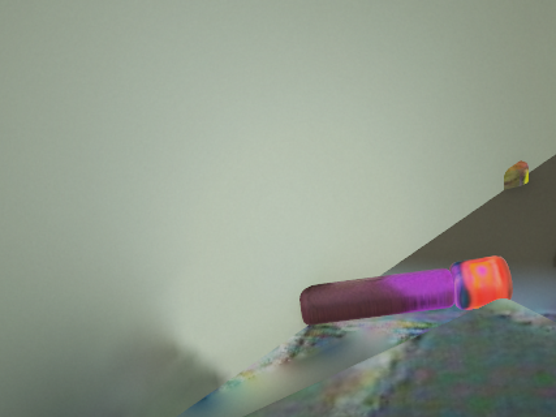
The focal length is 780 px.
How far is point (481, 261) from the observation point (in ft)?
1.062

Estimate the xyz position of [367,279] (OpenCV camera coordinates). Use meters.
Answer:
(0.038, 0.030, 0.327)

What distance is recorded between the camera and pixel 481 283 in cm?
31.8

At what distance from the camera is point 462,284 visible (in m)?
0.318

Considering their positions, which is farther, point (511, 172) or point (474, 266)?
point (511, 172)

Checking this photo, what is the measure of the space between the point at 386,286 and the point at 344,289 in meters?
0.017

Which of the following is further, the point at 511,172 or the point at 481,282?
the point at 511,172

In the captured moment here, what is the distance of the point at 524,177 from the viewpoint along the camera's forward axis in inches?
16.07

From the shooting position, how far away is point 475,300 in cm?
31.9

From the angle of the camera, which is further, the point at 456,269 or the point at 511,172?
the point at 511,172

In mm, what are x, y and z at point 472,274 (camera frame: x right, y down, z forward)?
(80, 27, 319)

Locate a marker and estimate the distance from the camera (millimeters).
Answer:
(473,287), 318 millimeters

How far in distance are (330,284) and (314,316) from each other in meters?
0.015

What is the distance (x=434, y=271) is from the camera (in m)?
0.325

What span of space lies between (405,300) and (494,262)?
40 mm

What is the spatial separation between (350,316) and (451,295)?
0.138 ft

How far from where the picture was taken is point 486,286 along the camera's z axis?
1.042 ft

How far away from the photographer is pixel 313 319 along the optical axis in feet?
1.067
